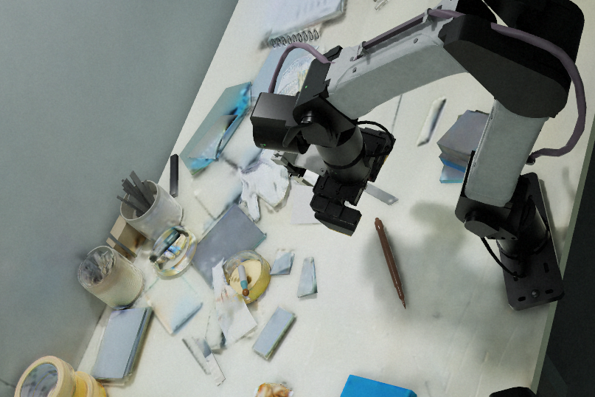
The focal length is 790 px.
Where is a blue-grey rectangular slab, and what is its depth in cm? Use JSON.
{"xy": [116, 327], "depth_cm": 134.8}
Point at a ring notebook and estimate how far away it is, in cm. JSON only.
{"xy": [315, 9], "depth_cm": 148.4}
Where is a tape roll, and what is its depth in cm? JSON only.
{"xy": [264, 278], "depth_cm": 123.2}
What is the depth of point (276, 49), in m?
1.503
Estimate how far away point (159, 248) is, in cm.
136.2
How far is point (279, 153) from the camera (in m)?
1.040
